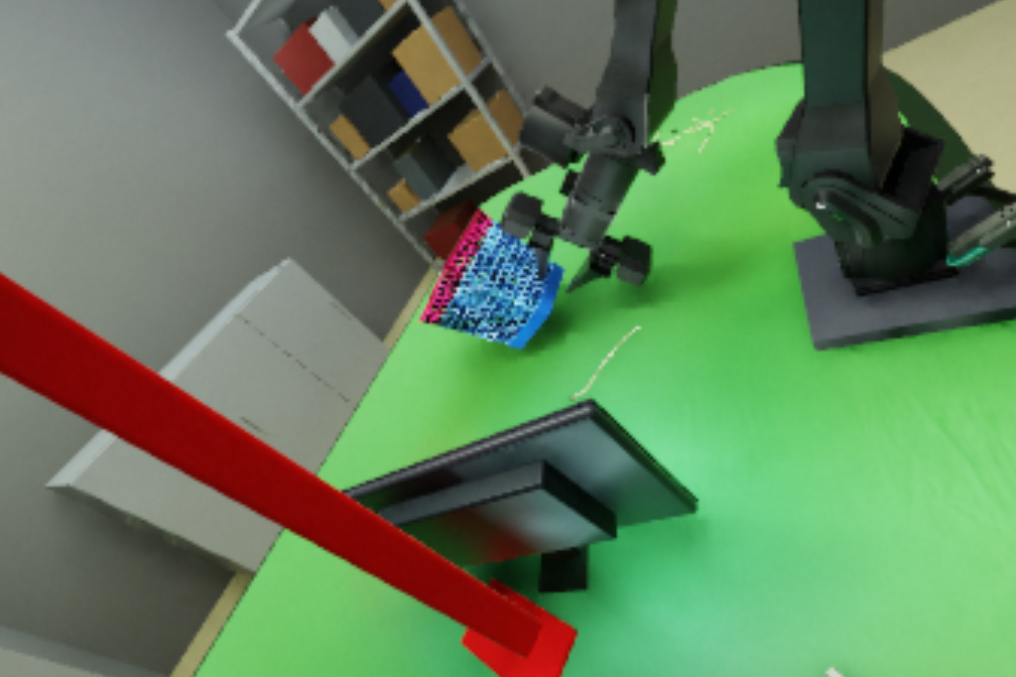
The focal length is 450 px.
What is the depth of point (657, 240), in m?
0.64
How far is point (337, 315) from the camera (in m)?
2.35
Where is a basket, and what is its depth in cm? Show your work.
Location: (524, 309)
Edge pixels: (445, 263), (543, 322)
Size in pixels = √((543 - 445)² + (322 - 263)²) = 114 px
Physical size ≈ 14.8 cm
Depth = focal length · physical size / size in pixels = 450 · 14.8 / 114 = 58.4 cm
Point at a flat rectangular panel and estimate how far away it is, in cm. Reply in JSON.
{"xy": [603, 491], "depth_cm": 31.6}
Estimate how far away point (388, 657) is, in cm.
42.2
